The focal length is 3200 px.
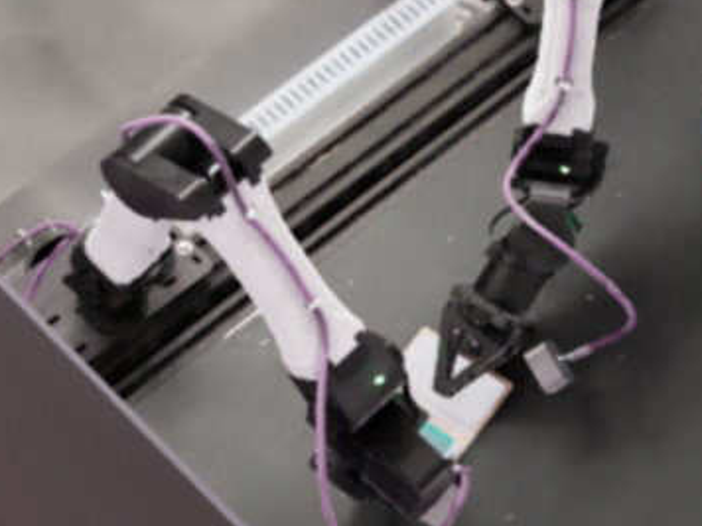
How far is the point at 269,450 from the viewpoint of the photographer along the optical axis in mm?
2967

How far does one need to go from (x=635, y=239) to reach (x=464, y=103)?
9.25 inches

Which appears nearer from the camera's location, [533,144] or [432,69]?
[533,144]

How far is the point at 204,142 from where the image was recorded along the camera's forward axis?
2659mm

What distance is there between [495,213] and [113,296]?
41.5cm

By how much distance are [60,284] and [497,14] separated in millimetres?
530

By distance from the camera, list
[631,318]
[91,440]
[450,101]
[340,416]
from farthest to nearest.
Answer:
[450,101] → [631,318] → [340,416] → [91,440]

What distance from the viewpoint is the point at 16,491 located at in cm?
230.5

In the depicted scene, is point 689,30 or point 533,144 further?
point 689,30

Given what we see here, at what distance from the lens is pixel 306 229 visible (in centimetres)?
311.4

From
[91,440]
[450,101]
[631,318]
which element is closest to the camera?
[91,440]

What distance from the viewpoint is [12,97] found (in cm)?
314.9

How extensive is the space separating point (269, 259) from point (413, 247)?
18.25 inches

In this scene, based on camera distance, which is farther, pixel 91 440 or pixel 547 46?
pixel 547 46

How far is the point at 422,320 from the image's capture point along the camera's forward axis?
3036mm

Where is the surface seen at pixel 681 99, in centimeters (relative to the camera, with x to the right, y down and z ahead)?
(32.7, -16.2, 316.2)

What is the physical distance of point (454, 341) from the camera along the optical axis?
298.7cm

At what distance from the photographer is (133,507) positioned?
2.078m

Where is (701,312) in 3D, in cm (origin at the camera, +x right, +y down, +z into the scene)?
(33.4, 4.7, 304.4)

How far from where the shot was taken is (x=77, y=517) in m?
2.210

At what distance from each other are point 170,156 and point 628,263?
60.1cm

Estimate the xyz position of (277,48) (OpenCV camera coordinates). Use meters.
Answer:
(-0.074, -0.214, 3.182)

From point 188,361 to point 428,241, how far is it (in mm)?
260
